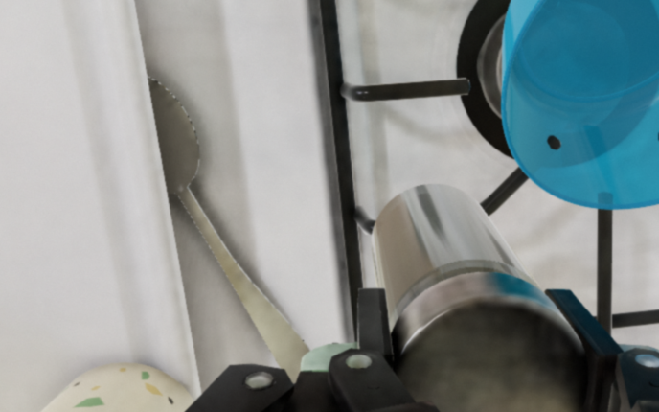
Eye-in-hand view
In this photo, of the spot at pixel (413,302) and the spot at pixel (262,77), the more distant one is the spot at pixel (262,77).
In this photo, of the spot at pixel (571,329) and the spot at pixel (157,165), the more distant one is the spot at pixel (157,165).
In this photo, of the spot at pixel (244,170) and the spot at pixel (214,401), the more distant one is the spot at pixel (244,170).
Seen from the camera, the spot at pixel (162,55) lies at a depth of twenty-eight centimetres.
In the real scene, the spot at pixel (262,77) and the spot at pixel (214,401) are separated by nineteen centimetres, point to point.
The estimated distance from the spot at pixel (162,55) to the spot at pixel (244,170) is six centimetres.
